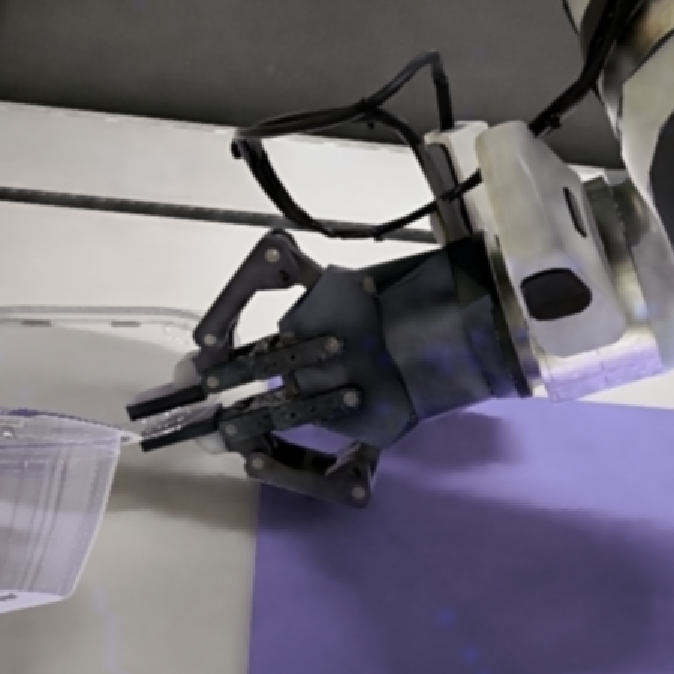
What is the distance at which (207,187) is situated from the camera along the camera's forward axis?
2.655 feet

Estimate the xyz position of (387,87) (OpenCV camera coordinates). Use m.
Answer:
(0.021, -0.104, 0.479)

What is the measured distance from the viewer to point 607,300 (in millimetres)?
427

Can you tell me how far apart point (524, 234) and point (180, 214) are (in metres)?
0.423

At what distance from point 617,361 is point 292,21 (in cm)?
52.1

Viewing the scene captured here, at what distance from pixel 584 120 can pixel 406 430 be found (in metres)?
0.515

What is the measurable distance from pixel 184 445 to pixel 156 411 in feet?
0.172

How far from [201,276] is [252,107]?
0.261 meters

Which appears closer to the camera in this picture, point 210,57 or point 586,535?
point 586,535

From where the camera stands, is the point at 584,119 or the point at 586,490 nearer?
the point at 586,490

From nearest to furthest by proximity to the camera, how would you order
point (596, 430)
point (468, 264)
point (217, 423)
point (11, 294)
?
1. point (468, 264)
2. point (217, 423)
3. point (596, 430)
4. point (11, 294)

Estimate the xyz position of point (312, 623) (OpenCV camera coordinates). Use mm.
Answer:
(-10, 118, 463)

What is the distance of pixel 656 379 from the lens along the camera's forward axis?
2.190ft

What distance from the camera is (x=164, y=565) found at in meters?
0.485

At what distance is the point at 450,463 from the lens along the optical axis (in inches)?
22.37

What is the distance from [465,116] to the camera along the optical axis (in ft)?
3.044

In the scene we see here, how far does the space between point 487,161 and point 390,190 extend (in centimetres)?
42.6

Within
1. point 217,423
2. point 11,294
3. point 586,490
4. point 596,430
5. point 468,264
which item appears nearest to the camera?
point 468,264

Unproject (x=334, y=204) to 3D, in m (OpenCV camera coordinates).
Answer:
(-0.002, -0.094, 0.814)

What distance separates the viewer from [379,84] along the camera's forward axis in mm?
912

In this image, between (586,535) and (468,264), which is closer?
(468,264)

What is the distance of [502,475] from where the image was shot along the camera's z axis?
56.5cm

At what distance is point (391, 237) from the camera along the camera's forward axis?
80.0 cm
